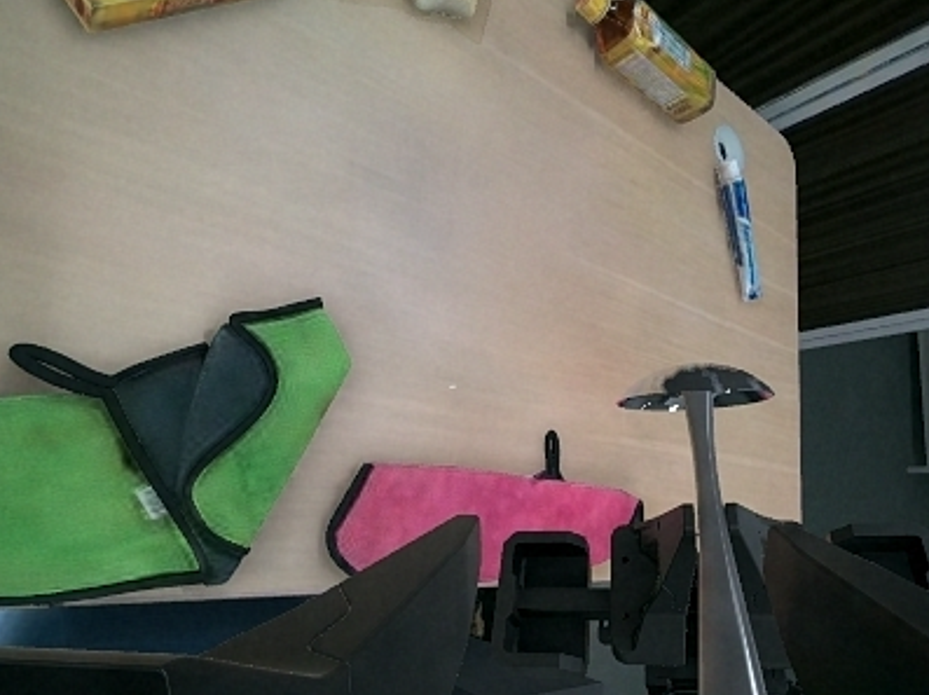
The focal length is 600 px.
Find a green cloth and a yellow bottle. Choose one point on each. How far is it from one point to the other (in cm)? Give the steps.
Green cloth: pixel (125, 480), depth ≈ 36.0 cm
Yellow bottle: pixel (677, 66), depth ≈ 71.0 cm
Difference in the image plane ≈ 60.0 cm
Depth difference = 71.0 − 36.0 = 35.0 cm
Total distance = √(difference in the image plane² + depth difference²) = √(60.0² + 35.0²) = 69.5 cm
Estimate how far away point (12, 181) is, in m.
0.35
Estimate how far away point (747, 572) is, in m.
0.21
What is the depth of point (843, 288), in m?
1.38
